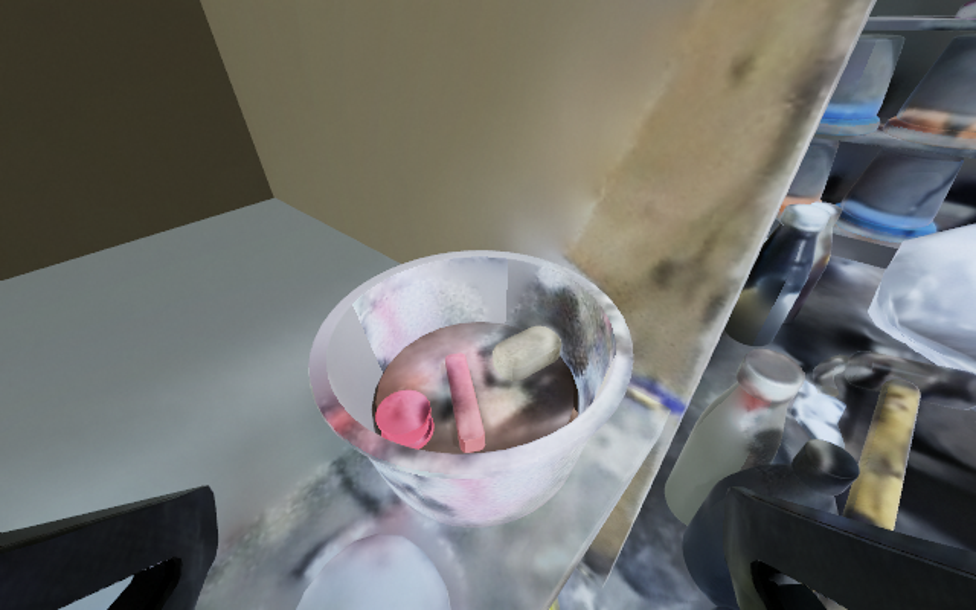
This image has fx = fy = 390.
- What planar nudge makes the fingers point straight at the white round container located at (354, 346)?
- 41 mm left and 18 mm up
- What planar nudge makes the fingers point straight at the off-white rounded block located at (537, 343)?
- 22 mm right and 18 mm up
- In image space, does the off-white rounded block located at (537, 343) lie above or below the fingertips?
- above
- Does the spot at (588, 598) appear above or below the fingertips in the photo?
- below
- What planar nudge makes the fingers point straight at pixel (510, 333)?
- 13 mm right and 18 mm up
